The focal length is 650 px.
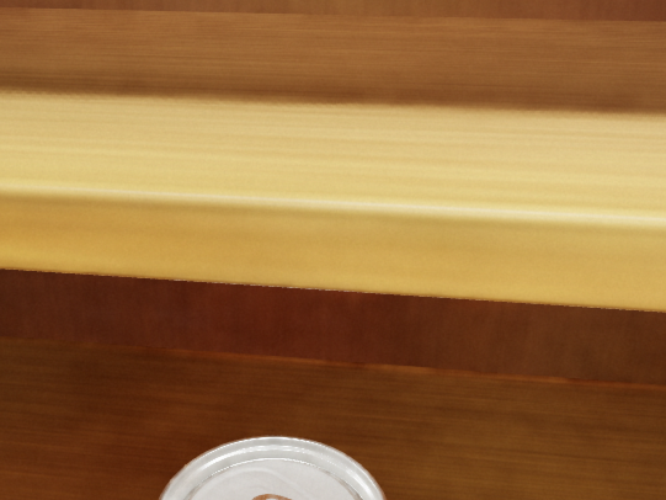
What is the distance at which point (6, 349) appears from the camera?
622 mm

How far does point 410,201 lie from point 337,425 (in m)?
0.438

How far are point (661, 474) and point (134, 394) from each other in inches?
17.06

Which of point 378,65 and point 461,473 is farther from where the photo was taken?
point 461,473

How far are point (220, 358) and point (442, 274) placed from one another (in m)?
0.511

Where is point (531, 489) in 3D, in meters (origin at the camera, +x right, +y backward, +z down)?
(0.147, -0.492, 0.179)

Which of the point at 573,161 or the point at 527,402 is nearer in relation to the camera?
the point at 573,161

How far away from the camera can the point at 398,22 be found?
1.503ft

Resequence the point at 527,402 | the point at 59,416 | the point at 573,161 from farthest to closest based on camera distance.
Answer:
the point at 527,402
the point at 59,416
the point at 573,161

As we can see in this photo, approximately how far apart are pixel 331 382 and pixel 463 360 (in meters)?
0.127

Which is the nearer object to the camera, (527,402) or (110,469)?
(110,469)

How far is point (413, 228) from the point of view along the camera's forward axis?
138mm

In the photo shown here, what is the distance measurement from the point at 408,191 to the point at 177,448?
42.8 cm

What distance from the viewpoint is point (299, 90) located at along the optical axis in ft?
0.782

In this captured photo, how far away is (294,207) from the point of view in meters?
0.137

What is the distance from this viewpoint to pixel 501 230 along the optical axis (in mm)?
137

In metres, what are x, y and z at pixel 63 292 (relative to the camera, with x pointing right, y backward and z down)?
(-0.262, -0.617, 0.041)

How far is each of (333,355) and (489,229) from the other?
505 mm

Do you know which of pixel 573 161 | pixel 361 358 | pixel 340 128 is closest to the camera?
pixel 573 161

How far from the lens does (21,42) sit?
0.335 meters

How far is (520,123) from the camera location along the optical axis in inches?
7.93

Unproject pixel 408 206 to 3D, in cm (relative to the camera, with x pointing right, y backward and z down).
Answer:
(1.5, -13.7, -0.9)

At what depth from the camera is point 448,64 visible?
299 millimetres
